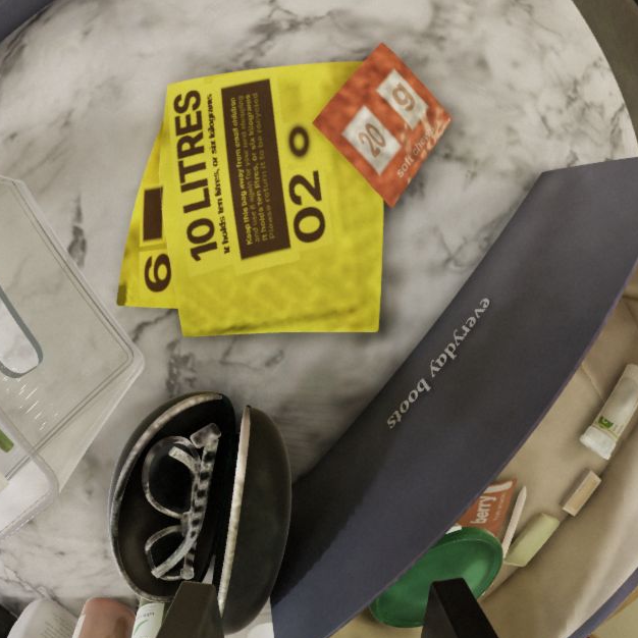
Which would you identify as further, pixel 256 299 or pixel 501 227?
pixel 501 227

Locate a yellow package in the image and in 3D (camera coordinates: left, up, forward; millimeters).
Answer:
(238,253), at (42, 35, 199)

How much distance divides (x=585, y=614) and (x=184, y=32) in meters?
0.526

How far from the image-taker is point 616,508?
0.842 feet

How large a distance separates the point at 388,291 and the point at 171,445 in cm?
14.8

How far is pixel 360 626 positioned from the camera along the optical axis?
0.184 meters

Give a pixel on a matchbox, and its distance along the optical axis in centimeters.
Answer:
(586, 477), 27.5 centimeters

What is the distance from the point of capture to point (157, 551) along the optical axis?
0.196 m

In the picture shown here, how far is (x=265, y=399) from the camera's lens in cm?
22.0

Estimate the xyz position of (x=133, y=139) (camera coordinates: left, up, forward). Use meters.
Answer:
(0.101, 0.100, 0.181)

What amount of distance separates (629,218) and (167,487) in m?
0.271

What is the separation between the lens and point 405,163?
20.1cm

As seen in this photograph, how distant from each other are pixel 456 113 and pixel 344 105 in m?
0.074

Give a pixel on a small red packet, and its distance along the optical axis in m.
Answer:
[377, 127], 0.193 m

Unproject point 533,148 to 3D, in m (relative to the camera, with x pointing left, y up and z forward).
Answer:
(-0.146, 0.119, 0.220)

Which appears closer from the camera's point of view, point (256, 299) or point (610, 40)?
point (256, 299)

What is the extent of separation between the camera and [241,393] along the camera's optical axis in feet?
0.712

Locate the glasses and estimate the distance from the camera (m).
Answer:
(188, 491), 0.203 m

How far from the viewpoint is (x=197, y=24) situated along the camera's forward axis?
17.3 centimetres

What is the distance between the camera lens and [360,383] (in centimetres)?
22.8

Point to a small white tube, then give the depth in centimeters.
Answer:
(620,412), 24.5 centimeters

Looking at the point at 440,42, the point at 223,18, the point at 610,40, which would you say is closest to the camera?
the point at 223,18
